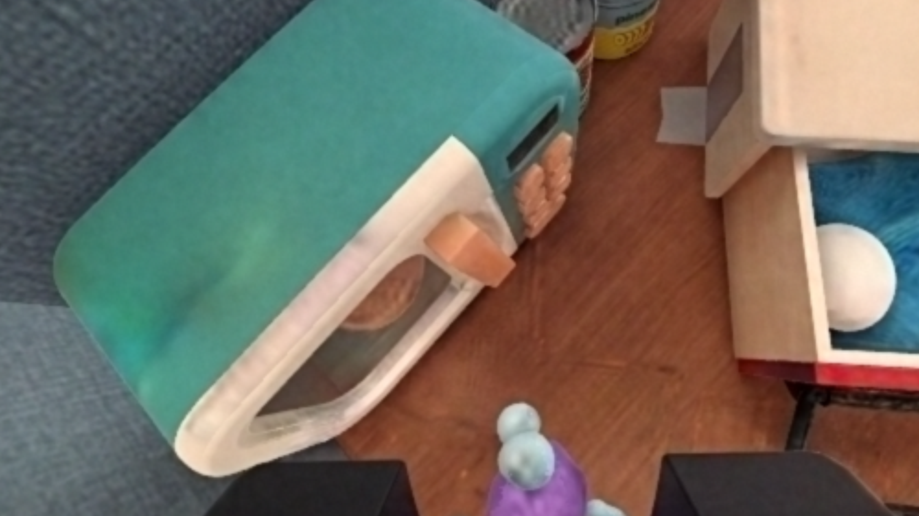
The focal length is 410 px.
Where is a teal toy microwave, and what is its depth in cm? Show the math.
Pixel: (428, 111)
Endpoints: (136, 398), (524, 29)
Size in pixels = √((524 − 136)² + (398 − 29)²) = 535 px
Real size ≈ 19.0 cm
Distance from the camera = focal length × real size / size in pixels = 410 × 19.0 / 535 = 14.6 cm
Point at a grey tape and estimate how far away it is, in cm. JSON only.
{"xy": [711, 102], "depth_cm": 28.1}
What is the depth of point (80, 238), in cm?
15.4
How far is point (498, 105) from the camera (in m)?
0.149
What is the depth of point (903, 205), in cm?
21.0
